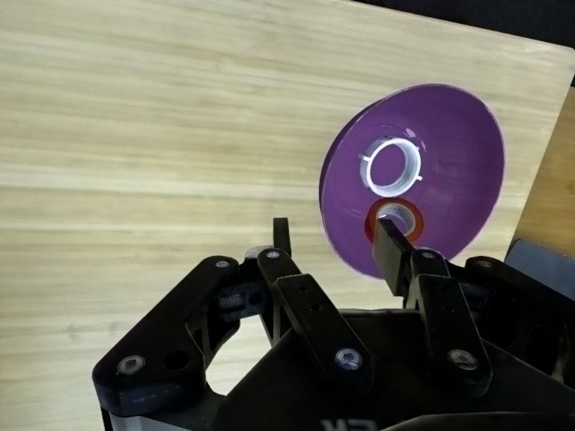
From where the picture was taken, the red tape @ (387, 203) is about 31.8 centimeters away.
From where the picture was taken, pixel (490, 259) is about 12.6 centimeters away.
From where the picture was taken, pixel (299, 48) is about 26.8 centimeters away.
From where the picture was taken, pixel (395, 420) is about 6.7 centimeters away.
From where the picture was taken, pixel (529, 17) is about 121.6 centimeters away.
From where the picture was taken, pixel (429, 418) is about 4.2 centimeters away.
